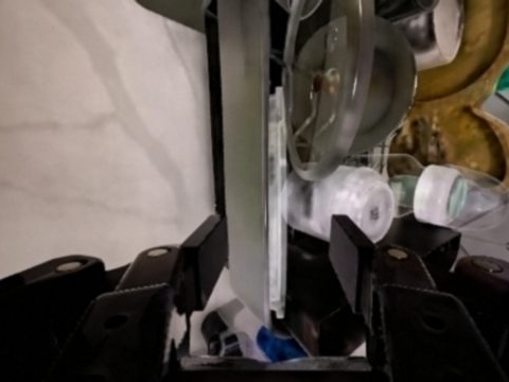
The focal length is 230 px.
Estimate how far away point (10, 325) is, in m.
0.048
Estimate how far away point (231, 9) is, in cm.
16.9
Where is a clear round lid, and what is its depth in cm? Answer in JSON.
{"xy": [275, 279], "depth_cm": 11.2}
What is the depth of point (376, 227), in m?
0.214
